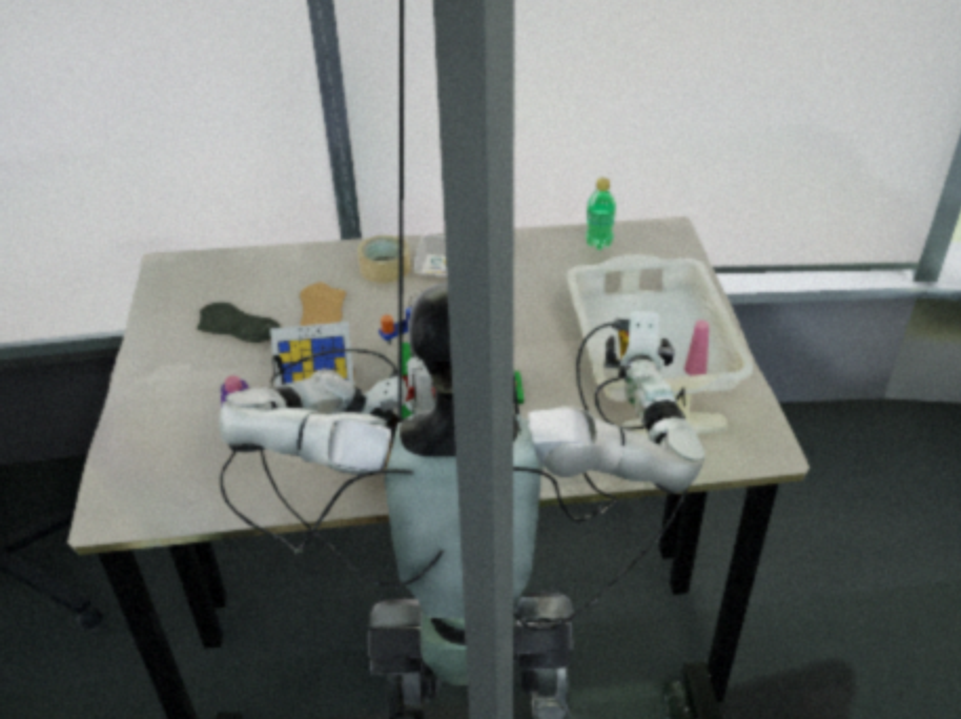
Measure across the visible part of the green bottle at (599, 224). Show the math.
Actual size ≈ 13.1 cm
Opposite edges: (598, 249), (602, 191)
Size in the image = √((602 - 598)² + (249 - 191)²) = 58 px
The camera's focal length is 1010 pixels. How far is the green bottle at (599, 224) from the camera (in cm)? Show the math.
Distance = focal length · actual size / size in the image = 1010 · 13.1 / 58 = 228.1 cm
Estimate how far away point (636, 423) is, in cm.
175.9
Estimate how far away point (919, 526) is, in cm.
261.8
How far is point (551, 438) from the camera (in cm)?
131.4
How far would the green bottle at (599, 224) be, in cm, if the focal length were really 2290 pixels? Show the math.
Distance = focal length · actual size / size in the image = 2290 · 13.1 / 58 = 517.2 cm
